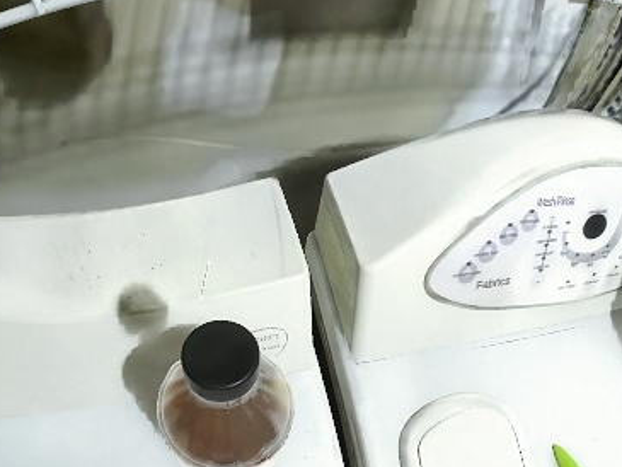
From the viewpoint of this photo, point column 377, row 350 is 368 mm away.
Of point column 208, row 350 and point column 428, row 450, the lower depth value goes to point column 208, row 350.
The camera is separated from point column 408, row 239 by 330 mm.
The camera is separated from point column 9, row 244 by 298 mm.
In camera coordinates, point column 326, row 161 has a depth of 740 mm.
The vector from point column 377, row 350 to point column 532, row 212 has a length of 167 mm.
